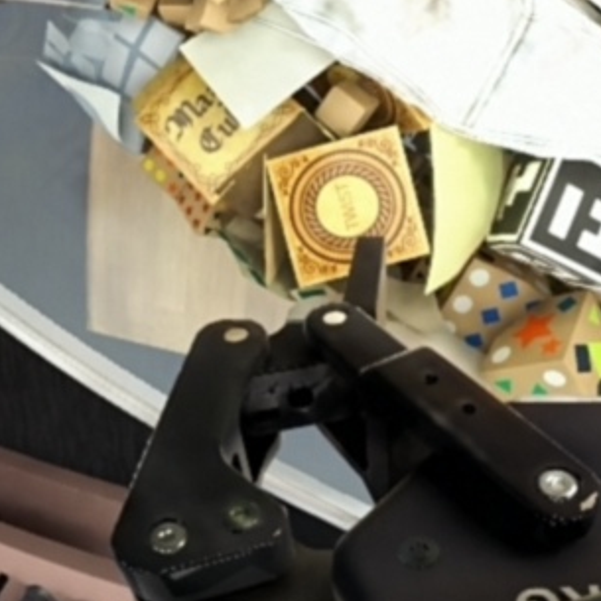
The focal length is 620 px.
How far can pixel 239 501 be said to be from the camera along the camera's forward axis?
0.08 metres

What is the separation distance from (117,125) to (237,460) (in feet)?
0.82

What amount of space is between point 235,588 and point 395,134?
0.22 metres

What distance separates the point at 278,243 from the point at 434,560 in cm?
23.5

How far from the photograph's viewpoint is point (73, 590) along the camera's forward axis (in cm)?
141.5

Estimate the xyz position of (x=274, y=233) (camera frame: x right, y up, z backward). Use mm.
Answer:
(-12, 31, -288)

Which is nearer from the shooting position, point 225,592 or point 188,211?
point 225,592

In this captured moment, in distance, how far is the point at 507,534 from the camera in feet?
0.24

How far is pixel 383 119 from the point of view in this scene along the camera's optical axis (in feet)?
0.92

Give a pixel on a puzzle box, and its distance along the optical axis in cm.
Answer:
(326, 221), 26.6 cm

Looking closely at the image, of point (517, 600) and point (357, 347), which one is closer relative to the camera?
point (517, 600)

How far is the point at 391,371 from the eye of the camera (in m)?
0.10

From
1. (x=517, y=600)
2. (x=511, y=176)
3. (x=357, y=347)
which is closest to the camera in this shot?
(x=517, y=600)

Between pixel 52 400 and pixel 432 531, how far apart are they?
1.68m

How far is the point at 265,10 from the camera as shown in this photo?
24.1cm

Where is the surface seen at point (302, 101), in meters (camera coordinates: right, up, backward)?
(-0.001, 0.134, -0.408)

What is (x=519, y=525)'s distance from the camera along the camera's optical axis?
72mm

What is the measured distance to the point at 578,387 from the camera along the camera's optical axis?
11.68 inches
